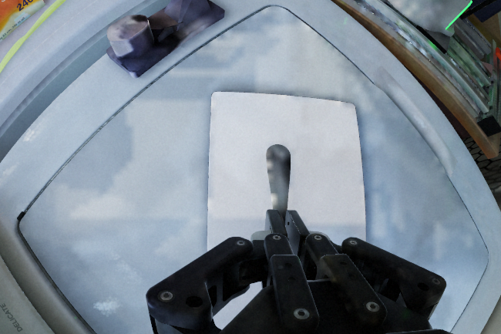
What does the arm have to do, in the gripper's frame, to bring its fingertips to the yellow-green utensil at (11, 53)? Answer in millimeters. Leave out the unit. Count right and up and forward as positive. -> (-363, 193, 162)
